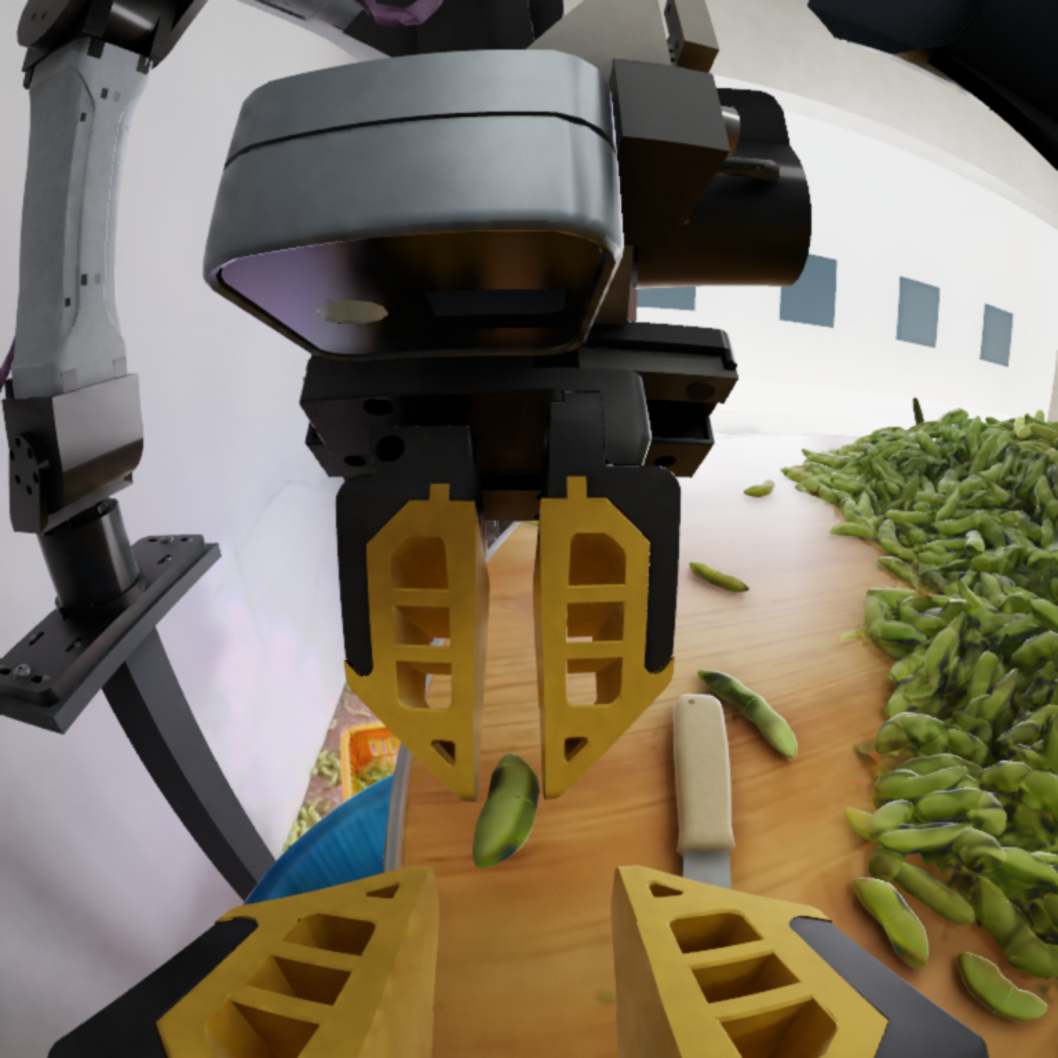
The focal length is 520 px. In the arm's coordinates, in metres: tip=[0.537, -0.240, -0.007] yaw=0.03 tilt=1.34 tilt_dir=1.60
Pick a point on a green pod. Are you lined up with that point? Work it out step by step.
Green pod: pixel (503, 831)
Where the gripper would land, going straight down: (528, 990)
Error right in the image ≈ -0.004 m
Error up in the image ≈ 0.011 m
Image right, in the arm's axes = (cos(yaw), sin(yaw)) = (cos(0.03), sin(0.03)) = (1.000, 0.030)
Image up, in the arm's axes = (-sin(yaw), cos(yaw)) = (-0.030, 1.000)
Move = error right × image right + error up × image up = -0.004 × (1.000, 0.030) + 0.011 × (-0.030, 1.000) = (-0.004, 0.011) m
Target = tip + move = (0.537, -0.240) + (-0.004, 0.011) = (0.533, -0.229) m
Length of the move = √((-0.004)² + 0.011²) = 0.012 m
Lined up (within 0.02 m)? 0.012 < 0.02, so yes
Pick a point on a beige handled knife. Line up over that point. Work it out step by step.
Beige handled knife: pixel (696, 748)
Where the gripper would land, going straight down: (528, 990)
Error right in the image ≈ 0.066 m
Error up in the image ≈ 0.087 m
Image right, in the arm's axes = (cos(yaw), sin(yaw)) = (cos(0.03), sin(0.03)) = (1.000, 0.030)
Image up, in the arm's axes = (-sin(yaw), cos(yaw)) = (-0.030, 1.000)
Move = error right × image right + error up × image up = 0.066 × (1.000, 0.030) + 0.087 × (-0.030, 1.000) = (0.063, 0.089) m
Target = tip + move = (0.537, -0.240) + (0.063, 0.089) = (0.600, -0.151) m
Length of the move = √(0.063² + 0.089²) = 0.109 m
Lined up to begin with (within 0.02 m)? 0.109 ≥ 0.02, so no
